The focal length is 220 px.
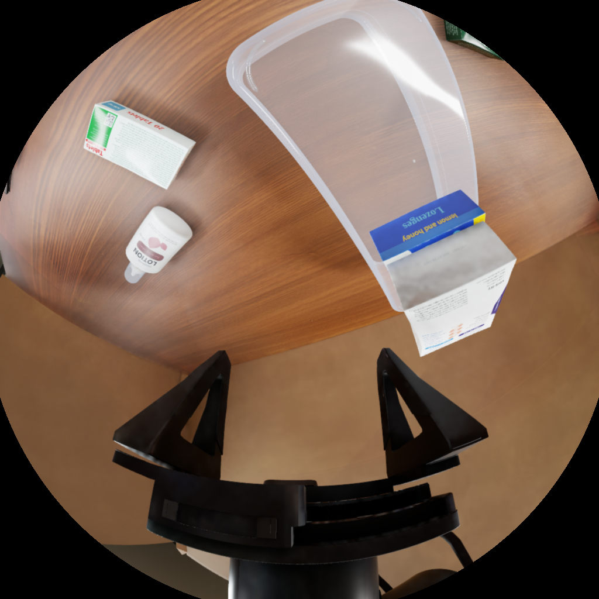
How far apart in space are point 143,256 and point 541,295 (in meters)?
0.733

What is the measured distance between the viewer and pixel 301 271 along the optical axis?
32.2 cm

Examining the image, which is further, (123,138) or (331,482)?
(331,482)

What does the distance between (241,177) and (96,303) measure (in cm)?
44.4

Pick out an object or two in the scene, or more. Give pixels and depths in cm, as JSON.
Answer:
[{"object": "white box", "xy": [126, 140], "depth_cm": 11.3}, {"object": "clear plastic container", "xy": [321, 64], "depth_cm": 5.8}, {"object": "white small bottle", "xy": [168, 230], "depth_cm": 20.4}]

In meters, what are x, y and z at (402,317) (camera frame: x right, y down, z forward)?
(0.229, 0.040, 0.447)

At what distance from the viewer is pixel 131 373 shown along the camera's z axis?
0.544 meters

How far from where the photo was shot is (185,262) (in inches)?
11.24

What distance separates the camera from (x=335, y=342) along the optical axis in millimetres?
506

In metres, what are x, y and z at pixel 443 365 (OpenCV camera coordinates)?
(0.279, 0.129, 0.344)

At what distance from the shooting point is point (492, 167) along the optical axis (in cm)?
16.7

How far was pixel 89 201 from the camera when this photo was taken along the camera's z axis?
6.63 inches

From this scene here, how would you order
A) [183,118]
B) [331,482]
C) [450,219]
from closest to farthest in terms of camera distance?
[450,219] → [183,118] → [331,482]

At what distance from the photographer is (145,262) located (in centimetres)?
23.4

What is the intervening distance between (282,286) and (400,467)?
11.83 inches

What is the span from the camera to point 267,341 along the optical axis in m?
0.514

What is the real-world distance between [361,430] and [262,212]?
41.6 cm

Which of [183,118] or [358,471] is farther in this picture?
[358,471]
